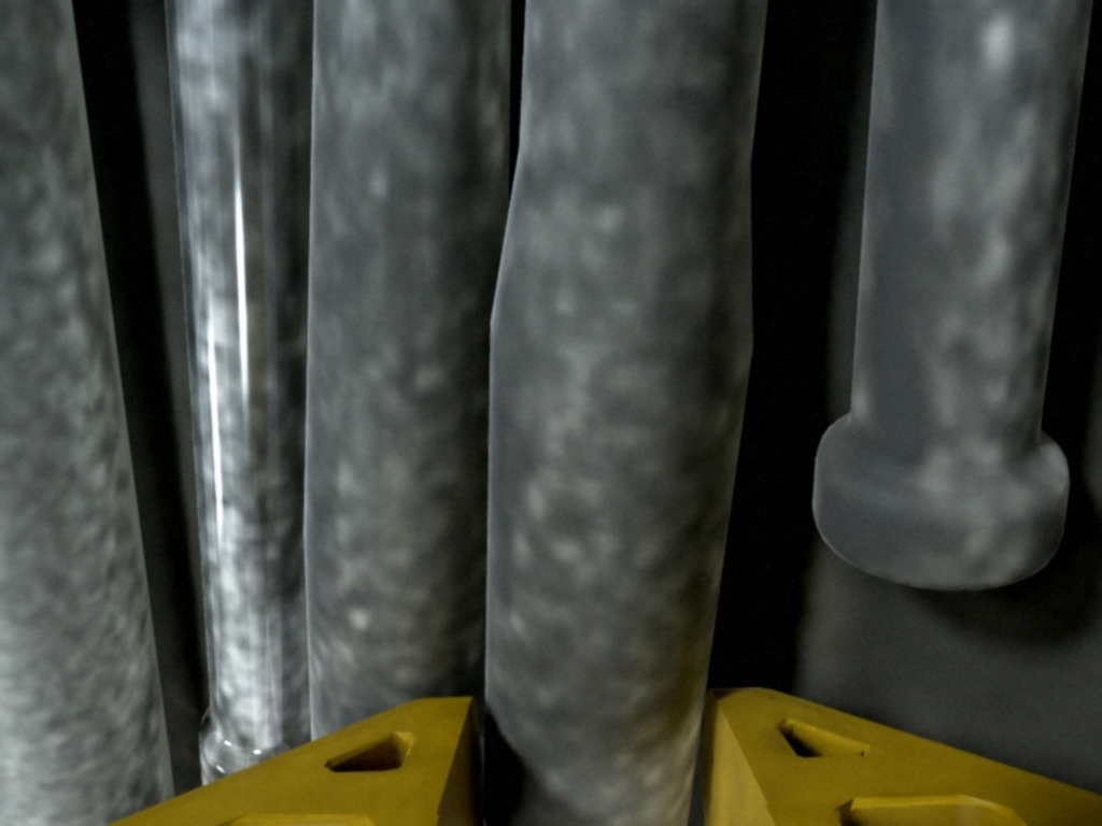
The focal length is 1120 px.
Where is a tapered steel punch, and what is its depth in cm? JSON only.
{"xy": [617, 418], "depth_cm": 7.0}
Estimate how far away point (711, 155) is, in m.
0.06
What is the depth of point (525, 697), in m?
0.08
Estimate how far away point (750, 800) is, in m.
0.08
